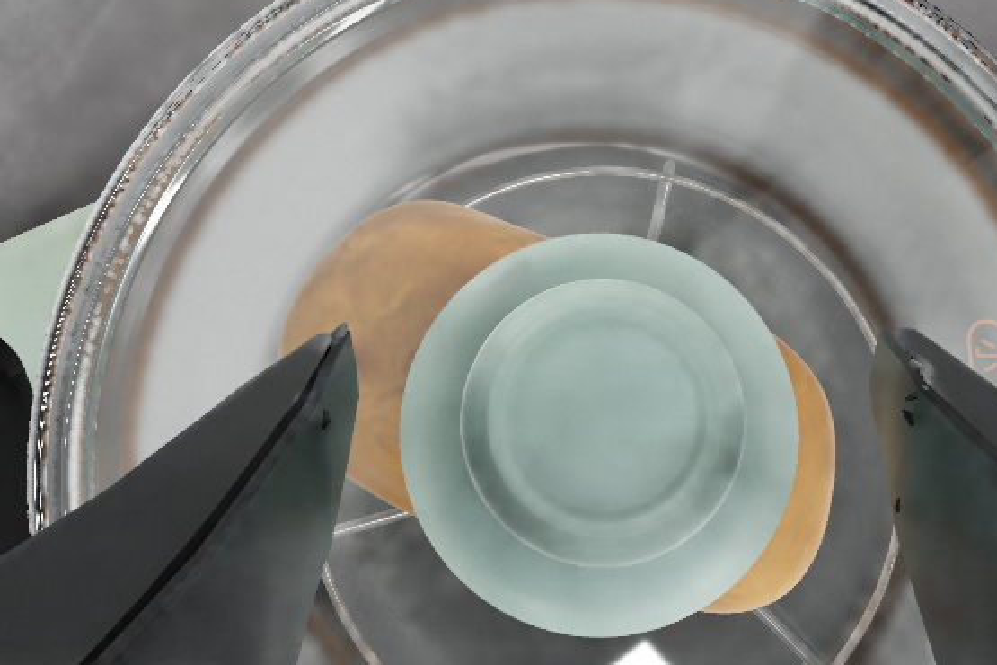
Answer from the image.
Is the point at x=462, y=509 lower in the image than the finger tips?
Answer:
Yes.
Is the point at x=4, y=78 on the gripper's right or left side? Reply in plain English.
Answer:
Measured against the claw, the point at x=4, y=78 lies left.
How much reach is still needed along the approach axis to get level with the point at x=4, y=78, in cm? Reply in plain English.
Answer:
The approach depth from the fingertips to the point at x=4, y=78 is about 19.8 cm.
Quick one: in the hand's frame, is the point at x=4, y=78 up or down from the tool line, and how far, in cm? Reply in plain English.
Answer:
The gripper's vertical error to the point at x=4, y=78, expressed in its own frame, is 4.5 cm down.
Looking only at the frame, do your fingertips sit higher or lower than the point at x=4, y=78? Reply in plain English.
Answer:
In the frame, the fingertips appear lower than the point at x=4, y=78.
